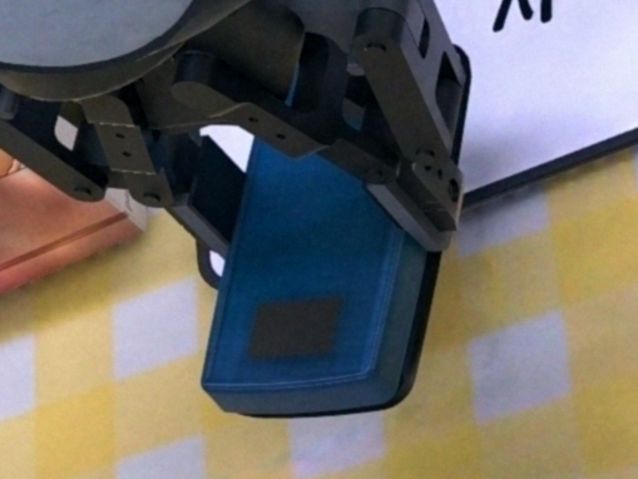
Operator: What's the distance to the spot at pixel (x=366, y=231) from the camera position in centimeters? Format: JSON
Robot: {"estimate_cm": 80.4}
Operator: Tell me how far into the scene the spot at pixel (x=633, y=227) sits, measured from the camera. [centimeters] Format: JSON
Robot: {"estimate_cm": 83.3}
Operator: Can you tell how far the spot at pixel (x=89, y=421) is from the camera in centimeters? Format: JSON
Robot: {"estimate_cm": 89.0}
